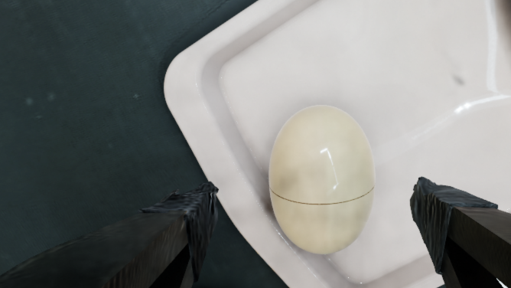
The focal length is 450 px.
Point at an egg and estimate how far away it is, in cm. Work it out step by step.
Position in the image: (308, 155)
Opposite edges: (270, 154), (372, 154)
Apparent span = 372 - 270 = 102 px
Physical span ~ 3.9 cm
Distance from the camera = focal length * physical span / apparent span = 450 * 3.9 / 102 = 17.2 cm
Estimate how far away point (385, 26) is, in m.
0.187
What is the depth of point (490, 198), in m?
0.211
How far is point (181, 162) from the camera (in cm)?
20.5
